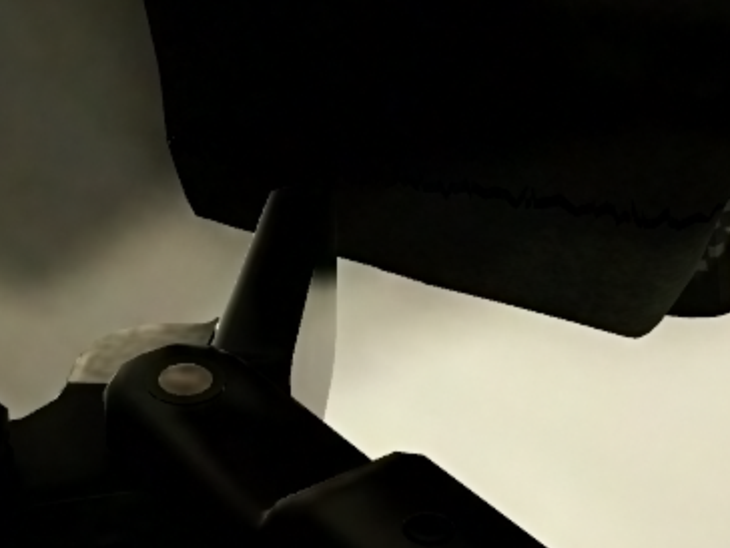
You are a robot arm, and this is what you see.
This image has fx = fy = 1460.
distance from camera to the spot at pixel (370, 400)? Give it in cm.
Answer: about 29.0 centimetres
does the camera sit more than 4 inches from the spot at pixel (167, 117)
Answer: yes
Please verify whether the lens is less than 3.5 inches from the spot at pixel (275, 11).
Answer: no
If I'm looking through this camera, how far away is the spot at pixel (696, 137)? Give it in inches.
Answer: about 8.2 inches
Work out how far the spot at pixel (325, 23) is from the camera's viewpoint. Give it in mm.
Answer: about 217 millimetres
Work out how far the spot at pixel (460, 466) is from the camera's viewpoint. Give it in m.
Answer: about 0.295 metres
